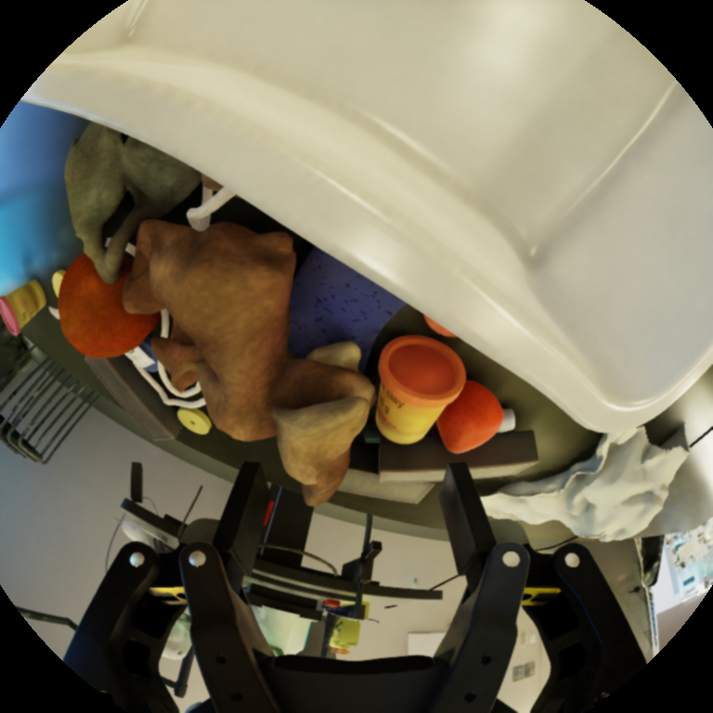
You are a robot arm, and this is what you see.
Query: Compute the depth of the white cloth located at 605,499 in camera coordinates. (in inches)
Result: 7.9 inches
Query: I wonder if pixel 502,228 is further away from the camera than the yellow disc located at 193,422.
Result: no
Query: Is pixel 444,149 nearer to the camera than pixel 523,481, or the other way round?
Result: pixel 444,149
